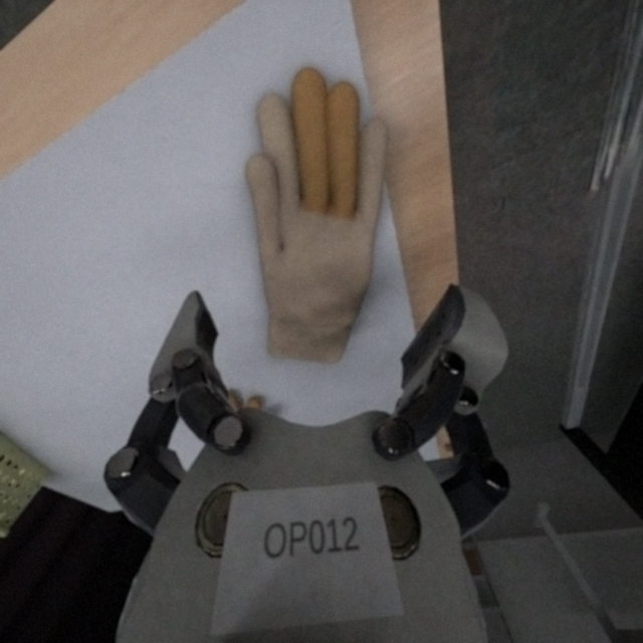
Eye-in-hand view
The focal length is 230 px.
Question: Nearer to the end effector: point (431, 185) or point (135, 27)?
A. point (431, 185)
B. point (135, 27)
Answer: A

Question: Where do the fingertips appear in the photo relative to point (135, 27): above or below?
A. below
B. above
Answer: A

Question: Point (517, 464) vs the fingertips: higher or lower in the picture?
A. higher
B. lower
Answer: B

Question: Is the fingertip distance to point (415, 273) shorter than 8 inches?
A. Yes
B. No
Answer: A

